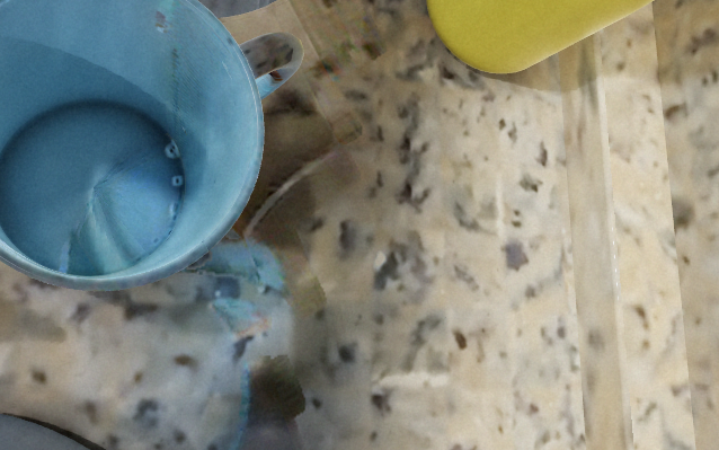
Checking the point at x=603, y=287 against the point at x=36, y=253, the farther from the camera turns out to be the point at x=603, y=287.
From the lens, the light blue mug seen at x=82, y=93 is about 23.1 centimeters away.
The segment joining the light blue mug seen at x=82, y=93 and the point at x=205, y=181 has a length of 5.2 centimeters.
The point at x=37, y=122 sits 23.0 centimeters from the camera.
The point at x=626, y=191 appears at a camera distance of 30.2 centimeters.
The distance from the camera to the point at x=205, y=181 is 22.2 centimeters.
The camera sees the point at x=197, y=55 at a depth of 19.7 centimeters.
